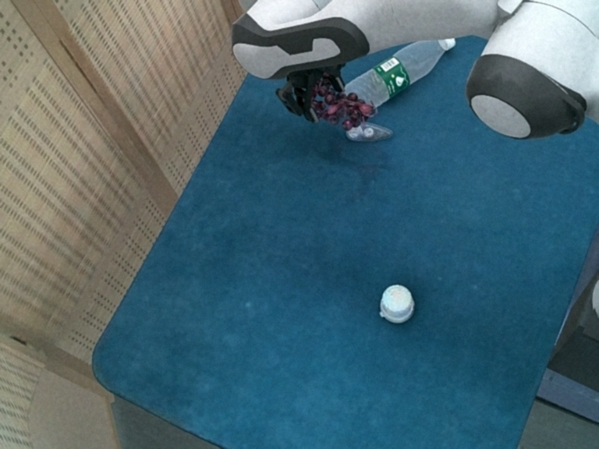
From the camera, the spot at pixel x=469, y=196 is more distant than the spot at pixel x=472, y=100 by 0.6 m.
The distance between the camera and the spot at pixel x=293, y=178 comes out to 1.4 m.
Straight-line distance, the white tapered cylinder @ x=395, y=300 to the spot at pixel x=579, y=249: 0.3 m.
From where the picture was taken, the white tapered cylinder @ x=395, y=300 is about 1.2 m away.
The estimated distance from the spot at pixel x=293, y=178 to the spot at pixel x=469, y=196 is 0.3 m.
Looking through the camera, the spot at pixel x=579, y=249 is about 1.2 m away.
